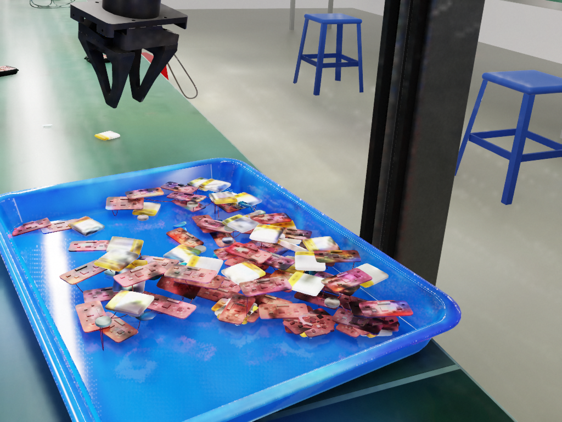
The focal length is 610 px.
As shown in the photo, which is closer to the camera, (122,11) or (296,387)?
(296,387)

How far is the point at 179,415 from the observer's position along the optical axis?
1.106 ft

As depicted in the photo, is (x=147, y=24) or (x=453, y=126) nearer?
(x=147, y=24)

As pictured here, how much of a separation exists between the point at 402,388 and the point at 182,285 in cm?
16.5

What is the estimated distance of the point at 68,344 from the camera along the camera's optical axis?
1.275ft

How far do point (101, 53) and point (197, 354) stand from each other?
1.249ft

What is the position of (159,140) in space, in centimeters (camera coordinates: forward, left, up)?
(76.2, 15.1, 8.7)

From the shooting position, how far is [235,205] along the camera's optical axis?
0.55 m

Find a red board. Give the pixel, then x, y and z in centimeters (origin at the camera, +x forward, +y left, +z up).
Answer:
[399, 309], at (40.2, -7.8, -6.5)

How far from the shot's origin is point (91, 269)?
0.44m

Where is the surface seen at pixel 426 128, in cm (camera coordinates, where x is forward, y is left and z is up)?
(93.5, -22.3, 12.5)

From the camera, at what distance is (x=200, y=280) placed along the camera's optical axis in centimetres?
40.4

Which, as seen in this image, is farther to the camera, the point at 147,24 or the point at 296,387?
the point at 147,24

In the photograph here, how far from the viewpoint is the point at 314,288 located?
0.41m

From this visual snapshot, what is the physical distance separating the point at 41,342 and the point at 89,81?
75.7 centimetres

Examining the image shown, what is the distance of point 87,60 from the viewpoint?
3.768ft

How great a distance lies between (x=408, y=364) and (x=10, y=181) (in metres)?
0.45

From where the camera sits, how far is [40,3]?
1.89 m
